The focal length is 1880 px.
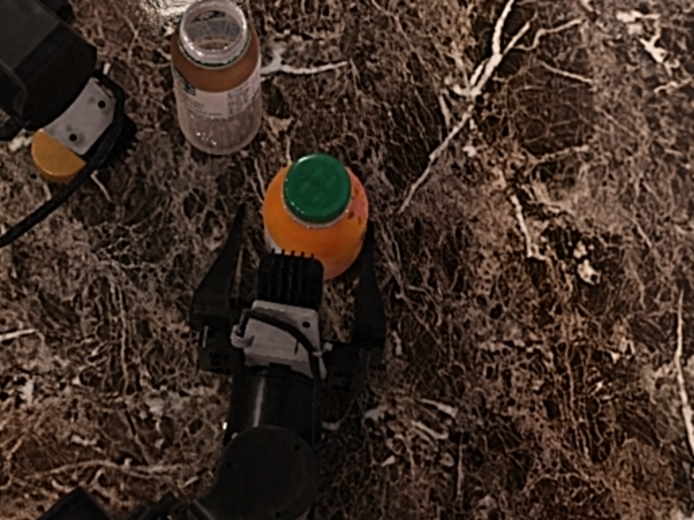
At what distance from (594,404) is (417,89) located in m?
0.236

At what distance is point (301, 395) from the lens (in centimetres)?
111.0

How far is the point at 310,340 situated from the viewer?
1.065 metres

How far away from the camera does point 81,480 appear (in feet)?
3.822

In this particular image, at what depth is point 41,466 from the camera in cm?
116.6

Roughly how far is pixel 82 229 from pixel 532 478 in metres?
0.326

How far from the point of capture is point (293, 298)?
1.054 meters

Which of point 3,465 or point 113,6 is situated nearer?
point 3,465

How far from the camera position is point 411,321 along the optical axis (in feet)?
3.931

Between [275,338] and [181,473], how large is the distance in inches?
5.79

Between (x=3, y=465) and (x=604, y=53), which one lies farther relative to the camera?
(x=604, y=53)

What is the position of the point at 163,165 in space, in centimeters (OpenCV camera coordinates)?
(-11.9, -6.1, 121.6)

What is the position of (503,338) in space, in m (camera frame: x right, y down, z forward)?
(0.099, 0.050, 1.198)

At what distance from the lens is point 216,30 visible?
114.5cm

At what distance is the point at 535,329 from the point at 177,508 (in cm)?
26.4

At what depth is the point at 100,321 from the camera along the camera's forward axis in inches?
46.84
